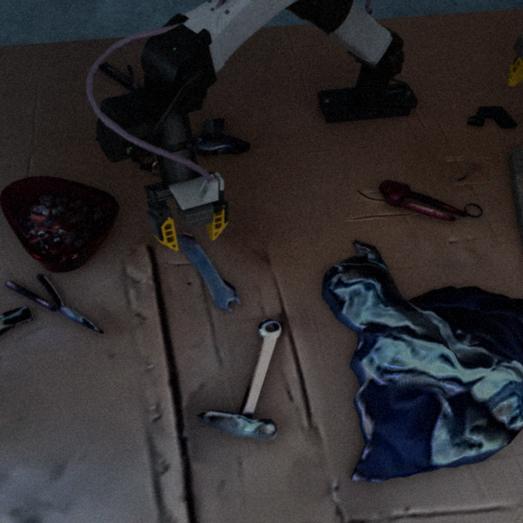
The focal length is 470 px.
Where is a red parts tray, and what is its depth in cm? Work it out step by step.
Pixel: (50, 197)
Edge pixels: (2, 211), (110, 238)
Size in the image = sqrt((110 - 2)^2 + (238 - 211)^2) = 111 px
Physical size ≈ 17.7 cm
Depth = focal length * physical size / size in the image = 470 * 17.7 / 111 = 74.9 cm
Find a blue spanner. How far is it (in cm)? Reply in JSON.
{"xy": [225, 296], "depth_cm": 74.0}
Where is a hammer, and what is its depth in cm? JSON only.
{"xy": [248, 426], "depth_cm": 61.3}
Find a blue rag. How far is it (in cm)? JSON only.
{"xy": [448, 344], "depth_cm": 65.8}
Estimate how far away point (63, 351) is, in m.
0.69
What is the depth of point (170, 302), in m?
0.74
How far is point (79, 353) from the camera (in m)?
0.69
